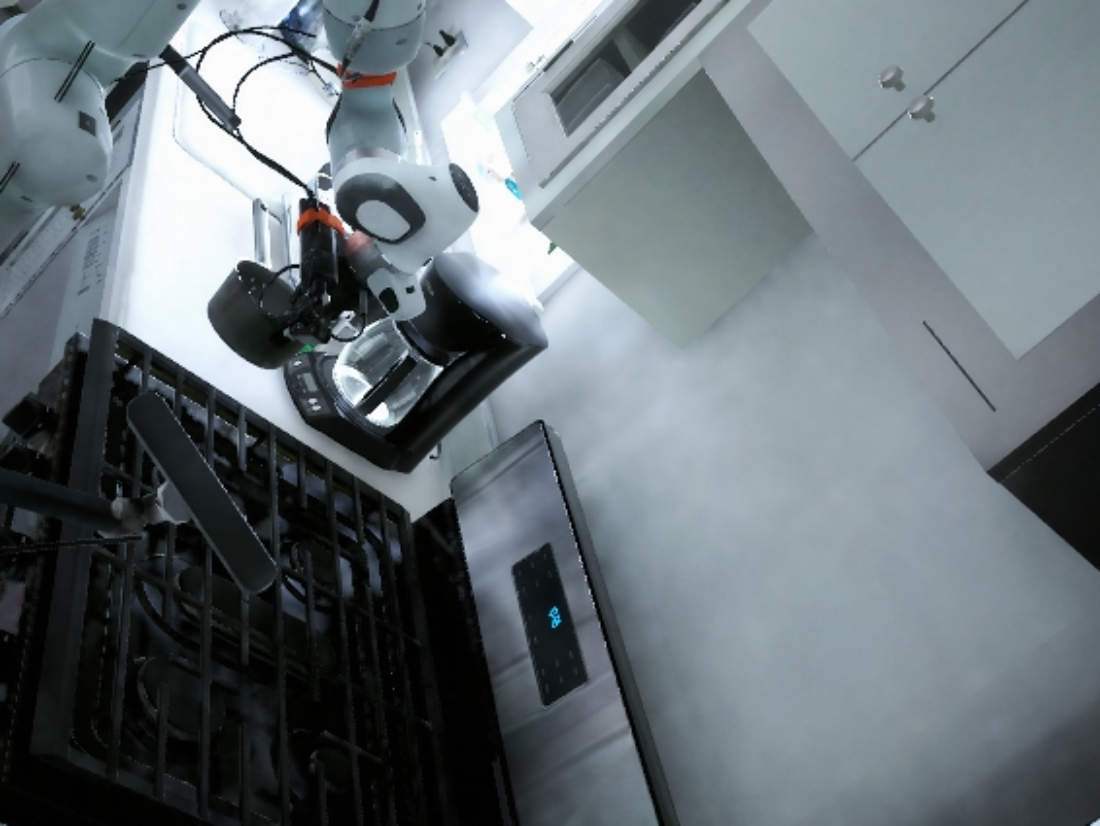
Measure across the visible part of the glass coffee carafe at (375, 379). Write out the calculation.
Real size ~ 13.4 cm
Edge pixels: (350, 406), (410, 344)
Size in pixels = sqrt((410 - 350)**2 + (406 - 344)**2) = 86 px
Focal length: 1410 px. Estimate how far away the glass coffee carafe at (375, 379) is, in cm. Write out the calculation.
Depth = focal length * real size / size in pixels = 1410 * 13.4 / 86 = 219.7 cm
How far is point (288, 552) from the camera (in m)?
1.886
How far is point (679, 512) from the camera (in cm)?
190.6
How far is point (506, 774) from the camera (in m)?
1.684
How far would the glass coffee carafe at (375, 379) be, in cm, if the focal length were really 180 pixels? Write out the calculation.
Depth = focal length * real size / size in pixels = 180 * 13.4 / 86 = 28.0 cm
